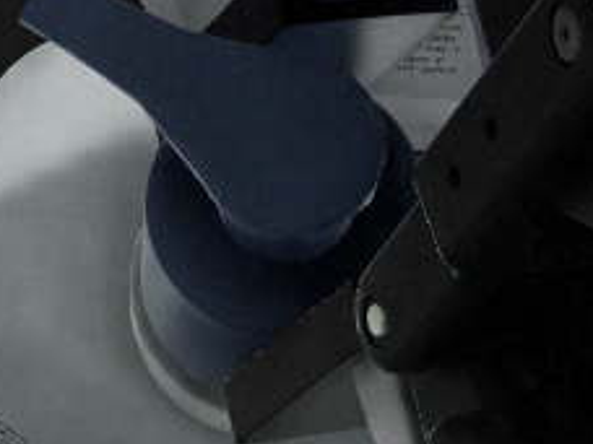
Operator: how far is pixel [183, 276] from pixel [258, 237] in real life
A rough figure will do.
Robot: 0.01 metres
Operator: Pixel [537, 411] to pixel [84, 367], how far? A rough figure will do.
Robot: 0.09 metres
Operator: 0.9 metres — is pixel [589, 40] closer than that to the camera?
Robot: Yes
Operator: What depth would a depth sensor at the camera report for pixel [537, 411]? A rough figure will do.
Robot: 0.50 metres
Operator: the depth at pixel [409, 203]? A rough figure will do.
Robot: 0.54 metres
